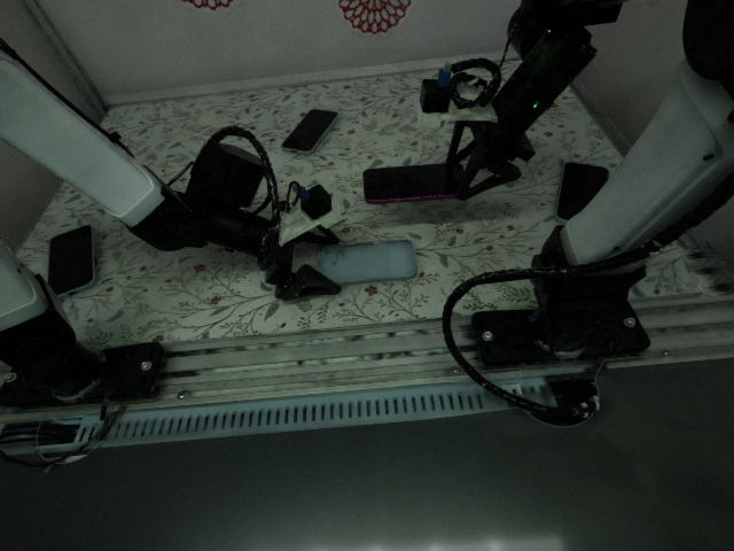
Does the black phone near (312,134) appear deeper in the image than point (215,324)? -> yep
For this photo, is point (592,210) or point (543,293) closer to the camera? -> point (592,210)
What's nearer the camera in this picture, point (274,212) or point (584,192)? -> Going with point (274,212).
What's the range from the camera to point (585,342)? -> 452 mm from the camera.
Guess how far point (344,344) is from the lens. -> It's 511 mm away.
